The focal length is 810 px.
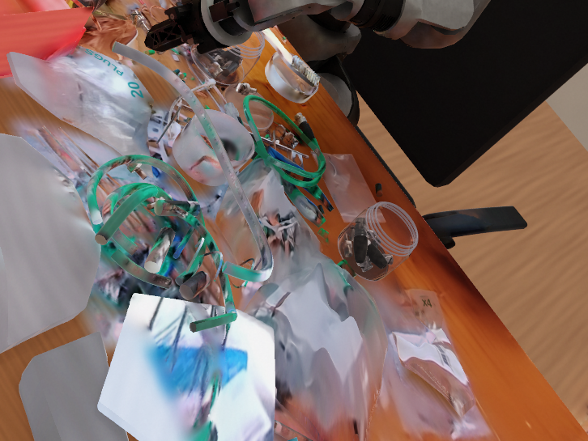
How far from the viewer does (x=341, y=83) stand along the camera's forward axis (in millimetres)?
1176

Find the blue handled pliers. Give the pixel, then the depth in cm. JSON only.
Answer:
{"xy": [306, 206], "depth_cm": 86.8}

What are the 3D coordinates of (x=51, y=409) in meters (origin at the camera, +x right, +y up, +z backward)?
(-0.173, -0.135, -0.575)

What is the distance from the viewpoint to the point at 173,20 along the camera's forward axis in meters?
0.80

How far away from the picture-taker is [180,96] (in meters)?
0.86

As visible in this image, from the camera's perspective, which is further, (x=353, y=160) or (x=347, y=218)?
(x=353, y=160)

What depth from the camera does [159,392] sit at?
624 mm

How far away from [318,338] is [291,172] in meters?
0.21

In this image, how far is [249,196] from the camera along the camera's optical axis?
0.81 m

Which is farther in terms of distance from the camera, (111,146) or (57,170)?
(111,146)

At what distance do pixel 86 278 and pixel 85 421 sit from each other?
121mm

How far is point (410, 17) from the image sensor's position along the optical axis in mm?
800

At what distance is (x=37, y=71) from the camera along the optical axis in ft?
2.42

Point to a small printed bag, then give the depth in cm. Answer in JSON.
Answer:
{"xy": [426, 307], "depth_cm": 90.6}

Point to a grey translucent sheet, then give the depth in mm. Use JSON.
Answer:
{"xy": [40, 269], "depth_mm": 628}

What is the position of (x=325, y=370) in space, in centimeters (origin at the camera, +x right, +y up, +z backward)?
(2.9, -13.7, -73.8)

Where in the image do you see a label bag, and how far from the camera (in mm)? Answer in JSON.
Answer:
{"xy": [434, 358], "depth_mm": 841}

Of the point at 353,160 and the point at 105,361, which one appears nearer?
the point at 105,361

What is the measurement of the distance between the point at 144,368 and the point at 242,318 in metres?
0.12

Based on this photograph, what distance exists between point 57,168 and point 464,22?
43.2cm

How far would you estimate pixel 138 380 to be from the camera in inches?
24.38
